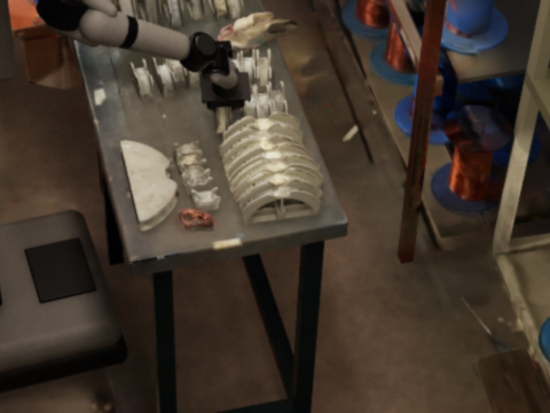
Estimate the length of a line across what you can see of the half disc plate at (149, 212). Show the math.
True size ≈ 8.6 cm
Edges: (128, 186), (169, 177)
Apparent size = √((169 - 128)² + (186 - 177)²) = 42 px
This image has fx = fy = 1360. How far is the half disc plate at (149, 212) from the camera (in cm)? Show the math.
Distance = focal length · true size / apparent size = 1360 · 8.6 / 42 = 278.5 cm
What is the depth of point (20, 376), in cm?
347.5
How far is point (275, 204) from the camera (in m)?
2.75
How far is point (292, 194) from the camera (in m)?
2.71
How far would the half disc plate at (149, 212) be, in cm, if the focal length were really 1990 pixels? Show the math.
Distance = focal length · true size / apparent size = 1990 · 8.6 / 42 = 407.5 cm
